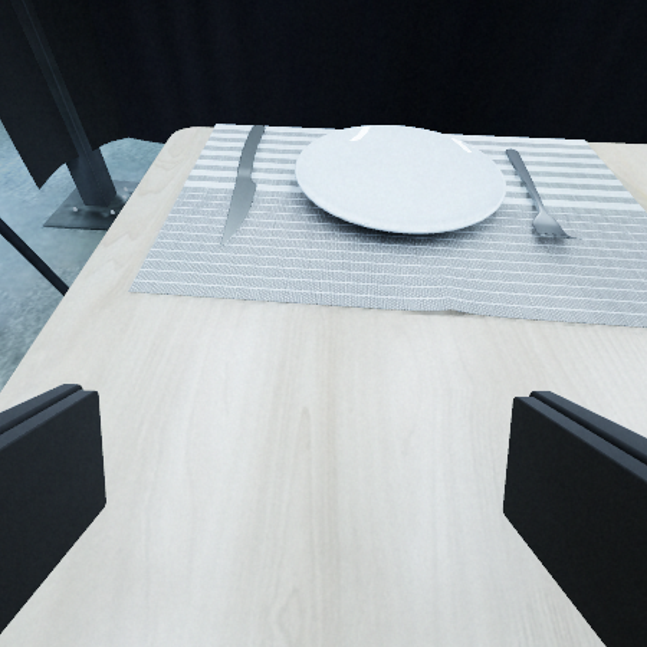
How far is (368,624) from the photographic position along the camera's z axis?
0.176 metres

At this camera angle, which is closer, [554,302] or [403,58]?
[554,302]

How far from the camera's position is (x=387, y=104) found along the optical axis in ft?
3.975

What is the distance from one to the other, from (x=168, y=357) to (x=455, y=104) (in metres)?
1.263

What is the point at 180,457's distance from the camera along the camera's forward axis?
218 mm

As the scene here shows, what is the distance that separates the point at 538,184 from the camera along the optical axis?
16.70 inches

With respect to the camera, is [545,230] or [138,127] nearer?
[545,230]

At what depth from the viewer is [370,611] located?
0.179m

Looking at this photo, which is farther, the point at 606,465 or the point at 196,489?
the point at 196,489

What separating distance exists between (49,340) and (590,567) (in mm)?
311

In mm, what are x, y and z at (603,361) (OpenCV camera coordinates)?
(186, 26, 279)

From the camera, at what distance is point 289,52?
1.123 meters

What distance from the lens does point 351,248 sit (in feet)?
1.125

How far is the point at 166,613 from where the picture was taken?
0.173 metres

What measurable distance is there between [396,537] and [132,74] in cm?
150.9

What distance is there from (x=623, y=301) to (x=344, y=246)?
21.7 centimetres

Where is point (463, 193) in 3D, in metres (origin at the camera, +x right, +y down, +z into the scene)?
(0.133, -0.126, 0.391)
